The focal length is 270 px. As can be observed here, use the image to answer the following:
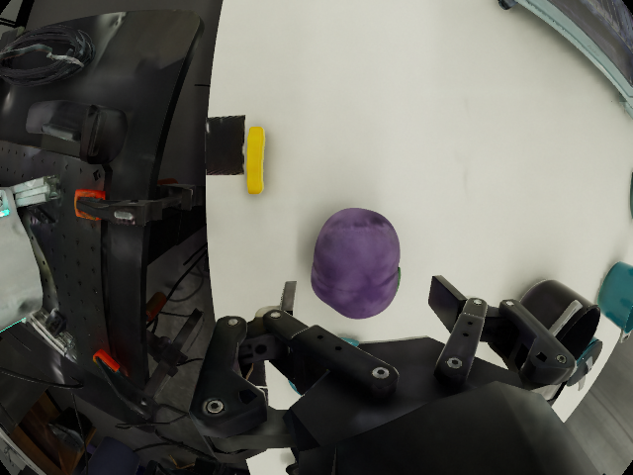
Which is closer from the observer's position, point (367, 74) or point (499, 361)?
point (367, 74)

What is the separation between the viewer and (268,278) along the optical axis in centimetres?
23.8

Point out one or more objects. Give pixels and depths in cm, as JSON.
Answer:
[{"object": "yellow french fry", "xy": [257, 178], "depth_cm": 20.0}, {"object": "purple toy eggplant", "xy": [359, 242], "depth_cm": 16.5}]

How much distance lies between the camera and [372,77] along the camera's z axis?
0.624ft

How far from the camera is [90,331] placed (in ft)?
0.77

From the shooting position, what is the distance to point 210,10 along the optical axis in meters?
0.75

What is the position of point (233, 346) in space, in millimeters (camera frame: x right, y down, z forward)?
(-31, 41, 91)

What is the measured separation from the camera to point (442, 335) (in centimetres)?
26.5

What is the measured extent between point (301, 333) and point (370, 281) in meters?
0.09

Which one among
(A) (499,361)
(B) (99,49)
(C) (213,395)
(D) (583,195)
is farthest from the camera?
(A) (499,361)

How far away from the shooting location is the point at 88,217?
18.4 cm

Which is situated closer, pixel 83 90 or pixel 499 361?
pixel 83 90

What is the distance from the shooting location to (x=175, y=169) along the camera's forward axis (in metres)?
0.94

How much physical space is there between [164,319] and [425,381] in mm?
1373

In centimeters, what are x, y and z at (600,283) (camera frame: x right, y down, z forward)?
(49.4, 8.0, 26.7)

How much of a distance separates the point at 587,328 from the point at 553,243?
12.7 cm

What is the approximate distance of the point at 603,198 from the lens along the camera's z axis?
8.83 inches

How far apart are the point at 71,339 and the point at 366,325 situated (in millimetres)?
386
